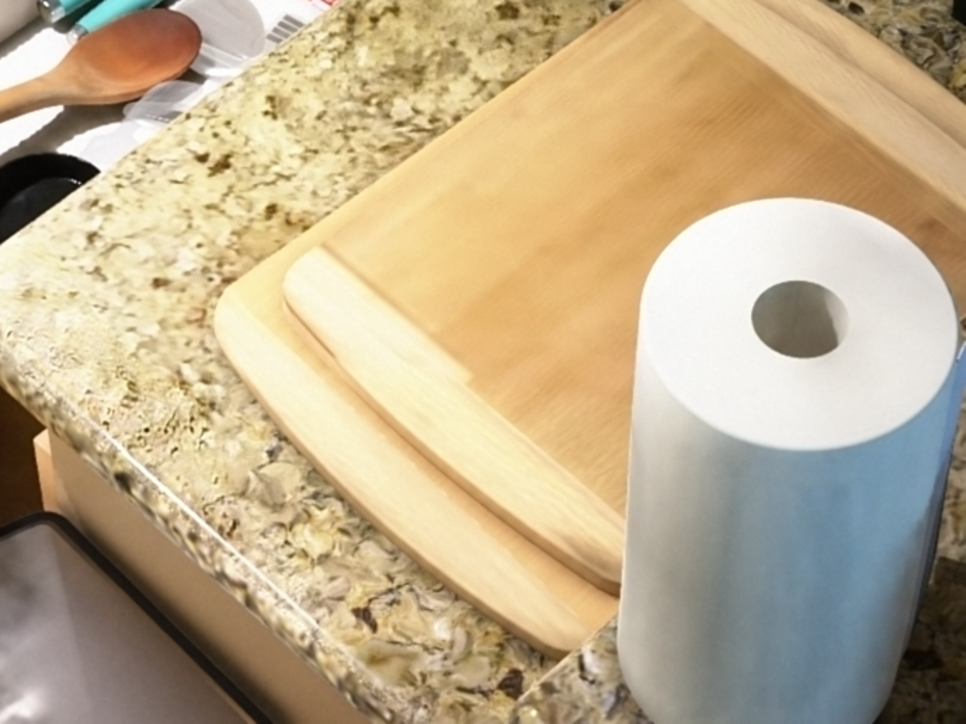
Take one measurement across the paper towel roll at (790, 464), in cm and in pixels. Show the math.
Actual size ≈ 15.1 cm
Edge pixels: (629, 454), (949, 475)
Size in pixels = √((949 − 629)² + (475 − 454)²) = 321 px
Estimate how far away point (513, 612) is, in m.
1.84
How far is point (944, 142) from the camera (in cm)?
200.6
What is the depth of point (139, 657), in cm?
209.0
